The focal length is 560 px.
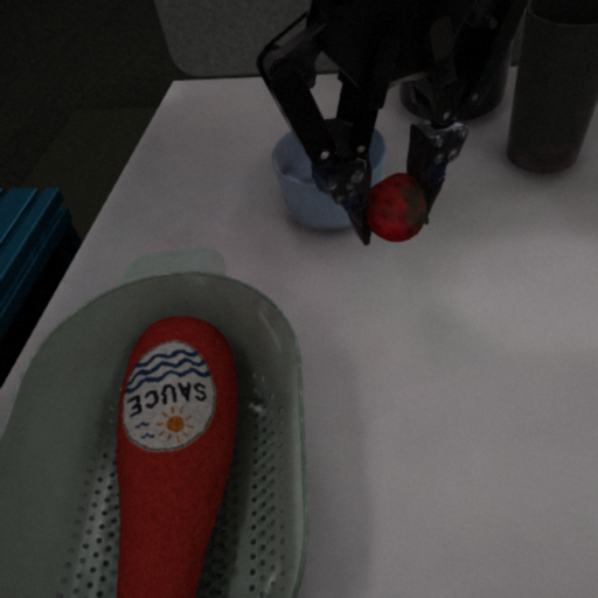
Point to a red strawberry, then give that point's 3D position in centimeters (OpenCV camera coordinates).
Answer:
(388, 213), at (5.3, -5.1, 33.4)

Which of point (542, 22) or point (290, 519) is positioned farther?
point (542, 22)

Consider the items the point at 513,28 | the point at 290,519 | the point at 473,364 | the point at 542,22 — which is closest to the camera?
the point at 513,28

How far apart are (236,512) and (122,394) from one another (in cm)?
10.9

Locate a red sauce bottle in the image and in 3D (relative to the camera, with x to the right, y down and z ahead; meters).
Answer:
(180, 508), at (-0.067, 0.119, 0.319)

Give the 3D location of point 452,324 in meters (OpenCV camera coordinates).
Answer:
(0.125, 0.020, 0.456)

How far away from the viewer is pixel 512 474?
37.1cm

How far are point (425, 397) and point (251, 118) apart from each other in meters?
0.44

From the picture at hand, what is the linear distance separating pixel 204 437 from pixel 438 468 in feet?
0.52

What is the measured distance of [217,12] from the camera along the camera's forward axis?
0.71 meters

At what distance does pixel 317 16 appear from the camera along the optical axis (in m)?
0.26

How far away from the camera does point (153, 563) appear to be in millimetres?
301

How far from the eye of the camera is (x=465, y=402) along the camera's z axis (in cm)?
40.9

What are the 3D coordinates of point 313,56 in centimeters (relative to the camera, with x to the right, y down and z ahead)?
(0.7, -11.2, 26.0)

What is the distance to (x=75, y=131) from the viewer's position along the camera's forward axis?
1.87 meters

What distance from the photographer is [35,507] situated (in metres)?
0.34

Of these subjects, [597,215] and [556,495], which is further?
[597,215]

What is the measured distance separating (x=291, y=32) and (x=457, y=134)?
0.47 metres

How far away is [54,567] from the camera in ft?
1.12
